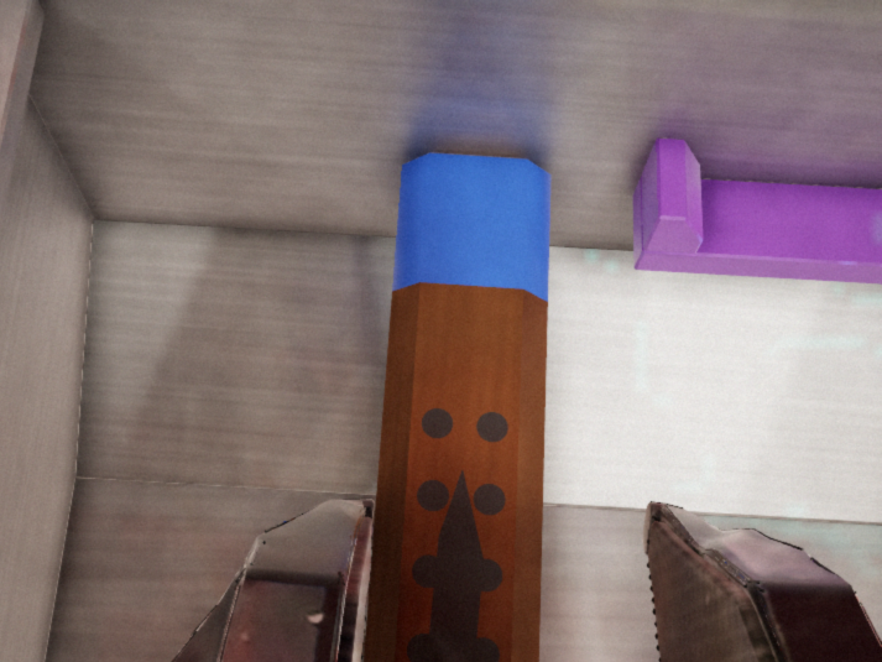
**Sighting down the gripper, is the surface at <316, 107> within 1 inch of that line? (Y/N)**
N.

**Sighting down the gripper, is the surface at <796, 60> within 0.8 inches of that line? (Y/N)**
N.

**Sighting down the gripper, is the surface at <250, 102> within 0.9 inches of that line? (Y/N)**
N.

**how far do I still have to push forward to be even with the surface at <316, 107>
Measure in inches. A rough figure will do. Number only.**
1

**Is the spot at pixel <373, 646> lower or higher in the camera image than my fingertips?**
Lower.

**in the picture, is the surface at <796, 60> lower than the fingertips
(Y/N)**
N.

